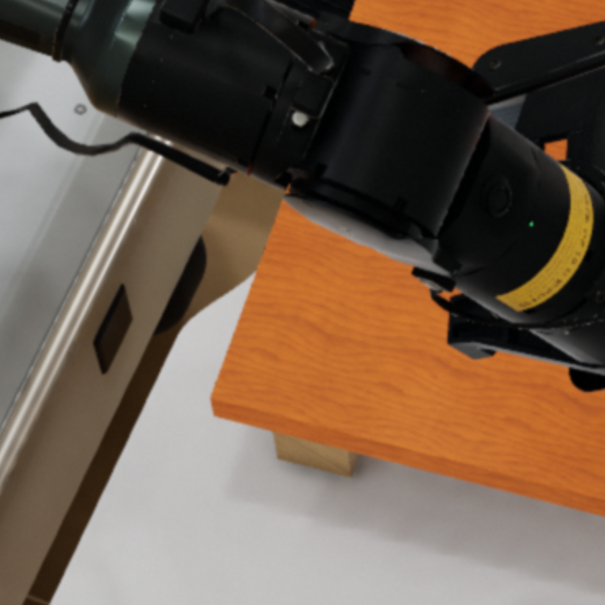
[INFO] point <212, 204> distance to camera: 2.26 metres
[INFO] straight-line distance point <568, 66> to point <102, 309>: 1.03 metres
[INFO] farther object (point <568, 66> | point <277, 592>): point <277, 592>
